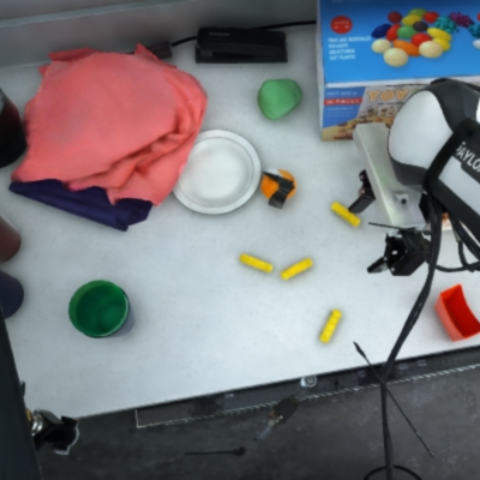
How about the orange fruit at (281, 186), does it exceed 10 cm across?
no
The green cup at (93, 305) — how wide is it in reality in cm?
It's about 8.4 cm across.
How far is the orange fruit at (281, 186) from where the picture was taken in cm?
Close to 92.1 cm.
